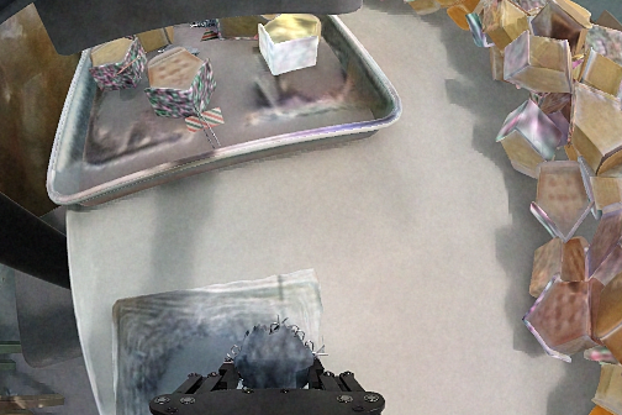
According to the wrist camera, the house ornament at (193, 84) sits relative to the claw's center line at 0.226 m up.
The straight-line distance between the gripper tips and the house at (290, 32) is 0.324 m.
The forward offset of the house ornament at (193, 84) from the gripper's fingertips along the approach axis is 0.055 m.
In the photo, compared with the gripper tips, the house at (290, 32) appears higher.
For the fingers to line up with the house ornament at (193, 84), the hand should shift 0.075 m left.
